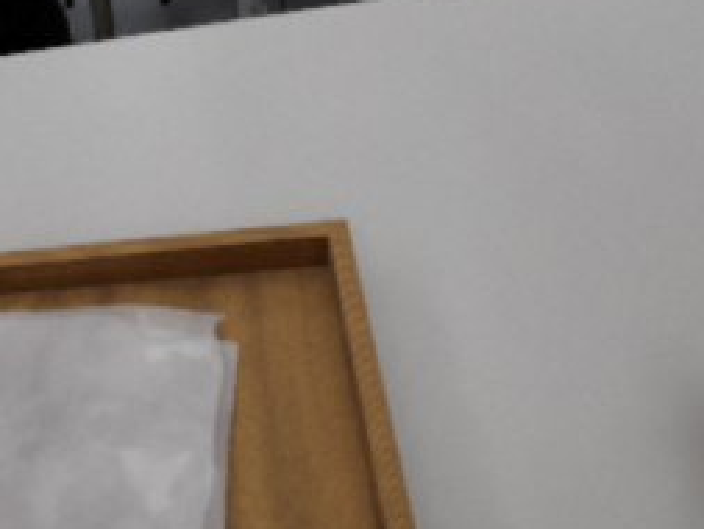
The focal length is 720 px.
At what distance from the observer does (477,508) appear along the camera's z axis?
0.243 m

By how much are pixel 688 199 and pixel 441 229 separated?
3.90 inches

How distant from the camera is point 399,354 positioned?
0.283 m

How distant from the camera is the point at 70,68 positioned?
0.407 meters

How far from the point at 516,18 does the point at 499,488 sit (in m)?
0.284

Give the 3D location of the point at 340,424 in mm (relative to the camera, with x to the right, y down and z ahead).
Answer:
(-5, 55, 251)

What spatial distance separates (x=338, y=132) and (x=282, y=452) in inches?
7.21

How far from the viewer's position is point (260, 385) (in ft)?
0.848

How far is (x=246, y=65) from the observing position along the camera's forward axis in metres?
0.411

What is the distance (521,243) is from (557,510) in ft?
0.384

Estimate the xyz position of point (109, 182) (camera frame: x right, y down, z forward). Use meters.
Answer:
(-0.118, -0.041, 0.341)

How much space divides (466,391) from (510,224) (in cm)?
8.8

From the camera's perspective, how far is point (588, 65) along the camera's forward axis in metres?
0.414

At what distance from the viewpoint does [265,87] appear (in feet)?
1.302

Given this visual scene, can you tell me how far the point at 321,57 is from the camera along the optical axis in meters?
0.417

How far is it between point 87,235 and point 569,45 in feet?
0.870

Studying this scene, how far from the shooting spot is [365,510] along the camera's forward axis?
0.755 feet

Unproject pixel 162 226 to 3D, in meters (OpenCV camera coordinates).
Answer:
(-0.087, -0.017, 0.322)
